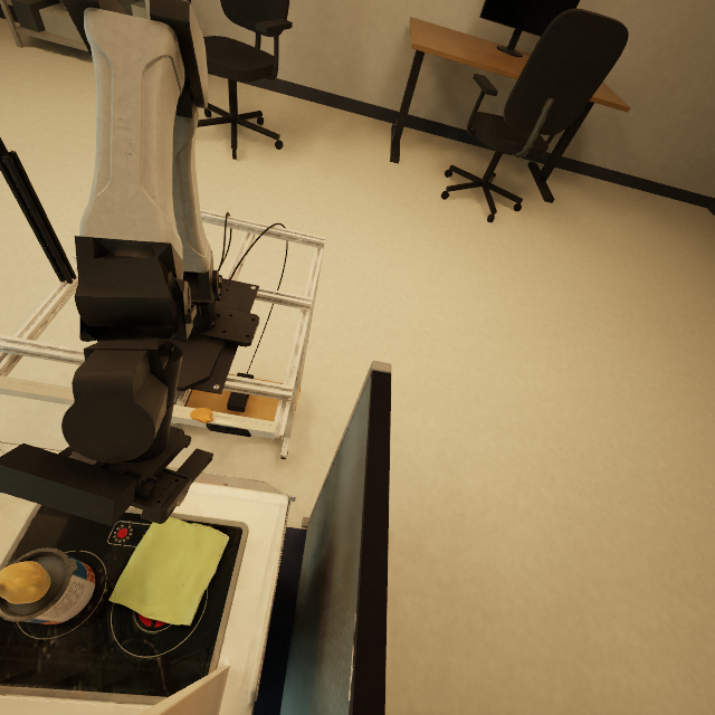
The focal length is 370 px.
### Q: distance between the spot at pixel (213, 253) and the tin can @ (77, 602) (centimeters)?
Best guess: 168.7 centimeters.

### distance from camera to the yellow potato @ (13, 581) (centimeters)?
I'd say 36.1 centimeters.

### How far away does the spot at pixel (266, 661) sit from the point where this was shot (centimeters)?
Around 96.9 centimeters.

